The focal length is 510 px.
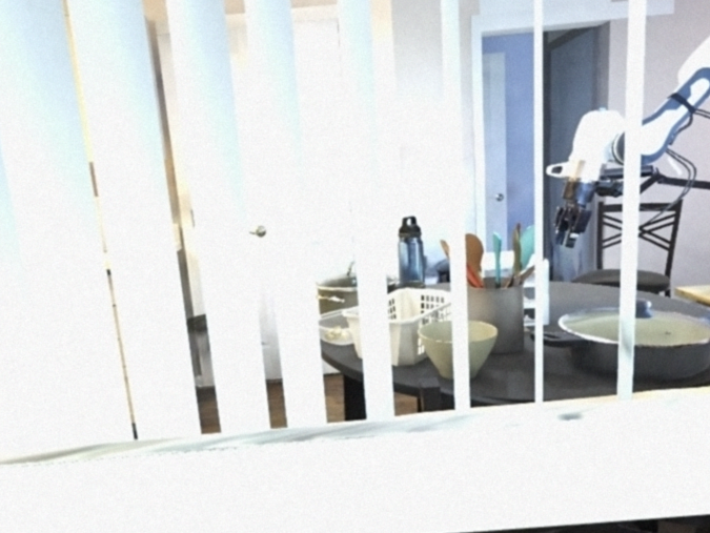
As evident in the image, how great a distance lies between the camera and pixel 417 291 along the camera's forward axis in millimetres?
1381

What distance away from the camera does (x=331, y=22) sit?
278.4 centimetres

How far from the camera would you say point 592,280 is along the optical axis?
3168 millimetres

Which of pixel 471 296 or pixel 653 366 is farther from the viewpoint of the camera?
pixel 471 296

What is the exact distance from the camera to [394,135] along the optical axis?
292.5 cm

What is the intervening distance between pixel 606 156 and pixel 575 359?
1.927 feet

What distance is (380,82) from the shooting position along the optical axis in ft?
9.42

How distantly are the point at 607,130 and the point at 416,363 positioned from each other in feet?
2.53

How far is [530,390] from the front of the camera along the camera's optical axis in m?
0.98

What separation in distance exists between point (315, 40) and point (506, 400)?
7.915 feet

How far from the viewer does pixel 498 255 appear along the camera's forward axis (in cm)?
109.1

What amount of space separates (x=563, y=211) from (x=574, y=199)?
2.39 inches

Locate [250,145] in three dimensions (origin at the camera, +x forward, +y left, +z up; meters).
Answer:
(2.826, 0.595, 0.680)

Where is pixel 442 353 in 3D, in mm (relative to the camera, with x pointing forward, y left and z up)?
(1012, -167, -172)

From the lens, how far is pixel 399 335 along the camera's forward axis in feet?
3.65

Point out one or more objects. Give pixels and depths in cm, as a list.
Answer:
- glass lid [669, 323]: 104.2 cm
- frying pan [655, 360]: 97.5 cm

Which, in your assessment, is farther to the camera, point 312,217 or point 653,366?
point 312,217

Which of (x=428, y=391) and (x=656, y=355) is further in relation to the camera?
(x=656, y=355)
